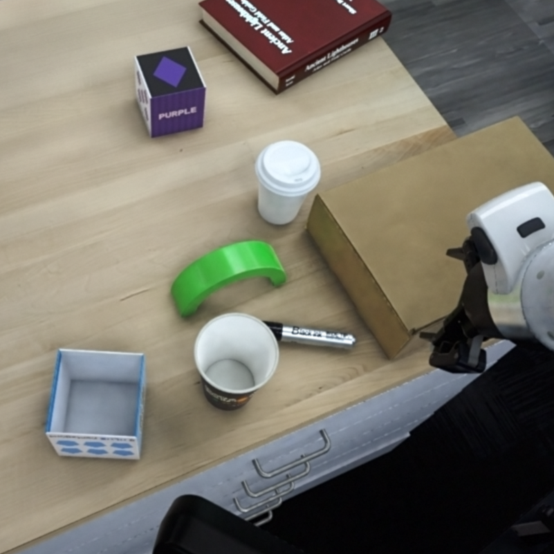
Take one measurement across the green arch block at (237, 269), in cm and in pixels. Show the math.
Real span: about 13.8 cm
Opposite edges: (171, 292), (276, 257)
Span in pixels = sqrt((276 - 171)^2 + (292 - 257)^2) = 111 px
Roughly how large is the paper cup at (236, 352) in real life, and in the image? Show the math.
Real span: about 10.0 cm
Opposite edges: (202, 387), (265, 324)
Span in pixels = sqrt((265 - 202)^2 + (387 - 324)^2) = 89 px
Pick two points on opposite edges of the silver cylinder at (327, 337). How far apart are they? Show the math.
Real span: about 8.8 cm
Opposite edges: (282, 332), (354, 341)
Span in pixels = sqrt((354 - 282)^2 + (341 - 332)^2) = 73 px
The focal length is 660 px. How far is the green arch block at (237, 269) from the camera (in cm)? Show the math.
Depth = focal length * real span / span in pixels = 660 * 13.8 / 111 = 82.1 cm
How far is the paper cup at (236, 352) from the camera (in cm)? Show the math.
Depth = focal length * real span / span in pixels = 660 * 10.0 / 89 = 74.2 cm
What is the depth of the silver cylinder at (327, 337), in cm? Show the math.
Depth = focal length * real span / span in pixels = 660 * 8.8 / 73 = 79.6 cm
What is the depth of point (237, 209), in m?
0.905
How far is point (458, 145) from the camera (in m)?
0.872
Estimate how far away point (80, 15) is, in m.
1.062
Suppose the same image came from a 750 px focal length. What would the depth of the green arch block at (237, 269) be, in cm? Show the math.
Depth = focal length * real span / span in pixels = 750 * 13.8 / 111 = 93.2 cm
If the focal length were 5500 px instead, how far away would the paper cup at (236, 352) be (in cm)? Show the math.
Depth = focal length * real span / span in pixels = 5500 * 10.0 / 89 = 618.0 cm
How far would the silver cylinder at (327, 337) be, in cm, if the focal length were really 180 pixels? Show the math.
Depth = focal length * real span / span in pixels = 180 * 8.8 / 73 = 21.7 cm
